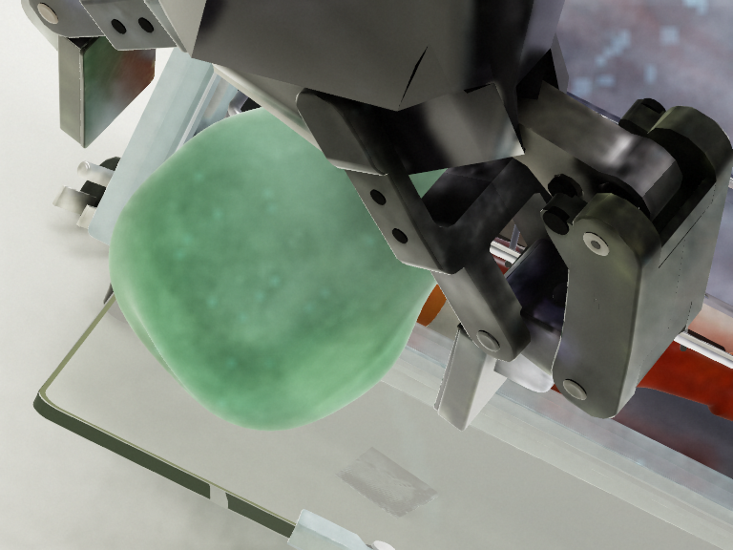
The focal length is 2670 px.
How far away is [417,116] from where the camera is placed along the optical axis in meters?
0.428

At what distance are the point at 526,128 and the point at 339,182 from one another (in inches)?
3.64

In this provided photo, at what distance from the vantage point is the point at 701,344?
1.812 ft

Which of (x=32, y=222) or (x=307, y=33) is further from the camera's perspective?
(x=32, y=222)

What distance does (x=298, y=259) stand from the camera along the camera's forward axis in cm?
50.2

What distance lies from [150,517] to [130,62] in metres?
0.121

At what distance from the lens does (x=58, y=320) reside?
662mm

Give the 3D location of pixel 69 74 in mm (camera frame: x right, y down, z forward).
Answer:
(-56, -38, 502)

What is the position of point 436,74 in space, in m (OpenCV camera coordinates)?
(0.010, -0.030, 0.397)

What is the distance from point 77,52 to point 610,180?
123 millimetres

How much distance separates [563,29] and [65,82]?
29.0cm

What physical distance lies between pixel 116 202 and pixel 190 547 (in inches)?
3.71

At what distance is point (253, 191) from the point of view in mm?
504

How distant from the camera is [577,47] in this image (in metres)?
0.772

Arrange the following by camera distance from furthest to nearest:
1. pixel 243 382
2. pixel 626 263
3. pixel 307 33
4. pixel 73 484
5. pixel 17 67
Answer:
pixel 17 67 → pixel 73 484 → pixel 243 382 → pixel 626 263 → pixel 307 33

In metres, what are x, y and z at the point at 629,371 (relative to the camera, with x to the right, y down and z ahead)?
(0.043, 0.016, 0.441)

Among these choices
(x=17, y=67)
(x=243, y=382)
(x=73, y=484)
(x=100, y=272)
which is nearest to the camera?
(x=243, y=382)

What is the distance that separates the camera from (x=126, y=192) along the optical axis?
0.634 metres

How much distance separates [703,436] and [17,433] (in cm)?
19.7

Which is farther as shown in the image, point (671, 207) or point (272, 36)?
point (671, 207)

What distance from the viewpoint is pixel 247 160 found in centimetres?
50.8

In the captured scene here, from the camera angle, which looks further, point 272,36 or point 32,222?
point 32,222

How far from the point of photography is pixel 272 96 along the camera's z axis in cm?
45.6
